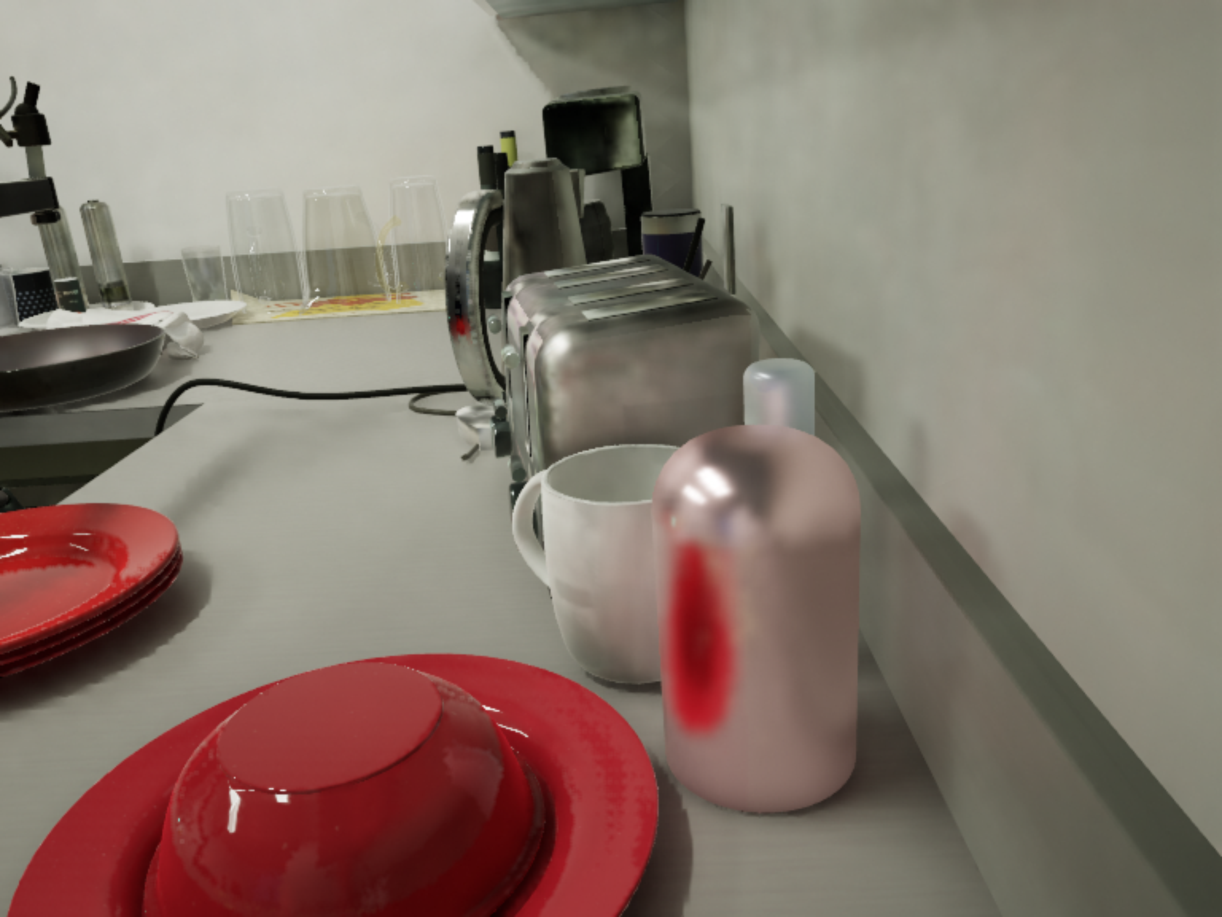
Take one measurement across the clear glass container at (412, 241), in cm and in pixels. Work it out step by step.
Actual size ≈ 22.4 cm
Endpoints: (412, 177), (412, 305)
Size in the image = 305 - 177 = 128 px
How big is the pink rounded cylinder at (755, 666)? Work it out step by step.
Actual size ≈ 16.8 cm
Endpoints: (755, 425), (755, 811)
Size in the image = 811 - 425 = 386 px
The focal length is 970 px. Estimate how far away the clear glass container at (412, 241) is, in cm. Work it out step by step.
Distance from the camera = focal length × actual size / size in the image = 970 × 22.4 / 128 = 169.8 cm
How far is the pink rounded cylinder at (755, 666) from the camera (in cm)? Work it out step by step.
Distance from the camera = focal length × actual size / size in the image = 970 × 16.8 / 386 = 42.2 cm
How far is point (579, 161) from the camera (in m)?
1.619
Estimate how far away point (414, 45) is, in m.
1.796
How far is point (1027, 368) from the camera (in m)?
0.359
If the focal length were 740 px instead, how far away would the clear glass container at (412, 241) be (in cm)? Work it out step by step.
Distance from the camera = focal length × actual size / size in the image = 740 × 22.4 / 128 = 129.5 cm
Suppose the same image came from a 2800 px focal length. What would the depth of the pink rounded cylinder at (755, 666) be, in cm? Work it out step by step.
Distance from the camera = focal length × actual size / size in the image = 2800 × 16.8 / 386 = 121.9 cm
